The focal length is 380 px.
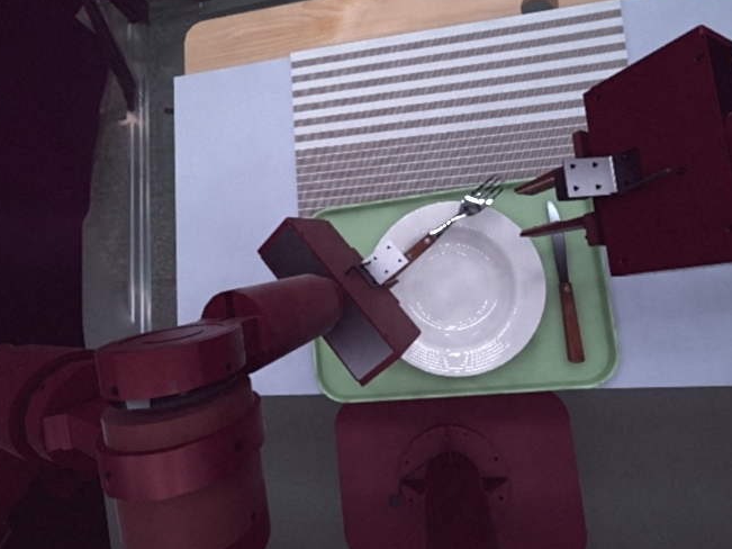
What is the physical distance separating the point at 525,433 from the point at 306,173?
2.549 ft

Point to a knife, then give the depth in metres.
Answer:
[575, 339], 0.461 metres

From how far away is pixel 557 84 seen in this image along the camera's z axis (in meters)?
0.50

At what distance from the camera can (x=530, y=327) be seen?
446 millimetres

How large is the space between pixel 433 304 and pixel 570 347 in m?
0.17

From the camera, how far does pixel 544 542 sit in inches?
34.16

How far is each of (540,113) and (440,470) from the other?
71.8cm

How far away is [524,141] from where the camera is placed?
0.50 metres

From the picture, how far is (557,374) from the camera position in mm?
472

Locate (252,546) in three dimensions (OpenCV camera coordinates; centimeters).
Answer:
(-4.8, 11.4, 15.8)

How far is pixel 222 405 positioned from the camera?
14.9 centimetres

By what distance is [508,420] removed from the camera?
2.949ft

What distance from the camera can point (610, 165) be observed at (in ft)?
0.88

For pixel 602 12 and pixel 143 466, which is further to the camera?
pixel 602 12

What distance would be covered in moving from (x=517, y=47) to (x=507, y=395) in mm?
726

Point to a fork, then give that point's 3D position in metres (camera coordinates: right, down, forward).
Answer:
(471, 207), at (0.120, -0.076, 0.429)

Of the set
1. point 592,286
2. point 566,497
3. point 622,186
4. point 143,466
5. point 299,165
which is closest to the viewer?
point 143,466

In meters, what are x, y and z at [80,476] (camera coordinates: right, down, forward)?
(-0.271, 0.191, 0.354)

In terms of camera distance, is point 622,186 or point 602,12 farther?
point 602,12
